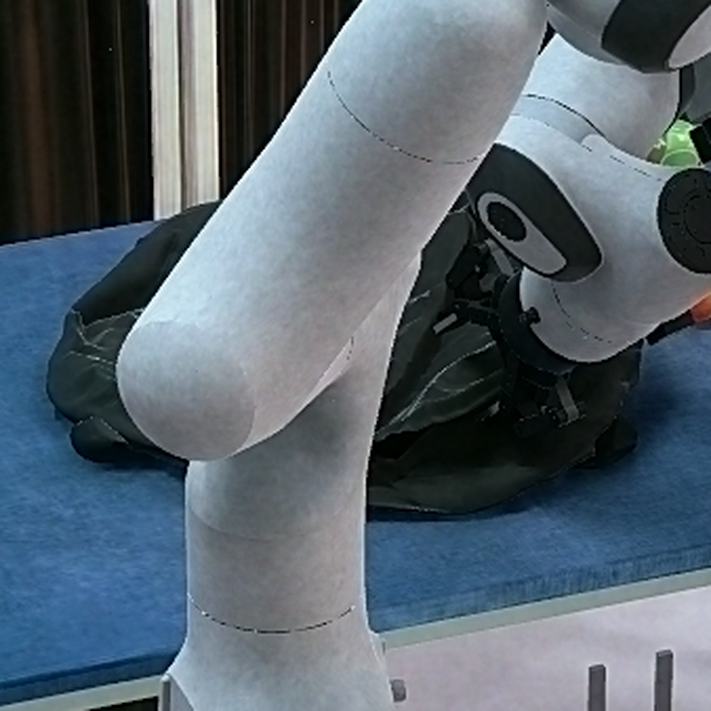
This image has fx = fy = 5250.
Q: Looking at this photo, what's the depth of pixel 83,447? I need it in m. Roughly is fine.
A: Estimated at 3.7 m.
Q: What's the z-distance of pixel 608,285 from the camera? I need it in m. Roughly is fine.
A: 3.4 m from the camera.
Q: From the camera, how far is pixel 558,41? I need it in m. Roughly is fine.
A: Somewhere near 3.4 m.
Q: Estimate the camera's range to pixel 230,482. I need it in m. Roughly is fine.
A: About 3.2 m.
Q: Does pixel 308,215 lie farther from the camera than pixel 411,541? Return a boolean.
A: False
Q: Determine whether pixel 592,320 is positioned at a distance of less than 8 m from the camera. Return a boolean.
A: True
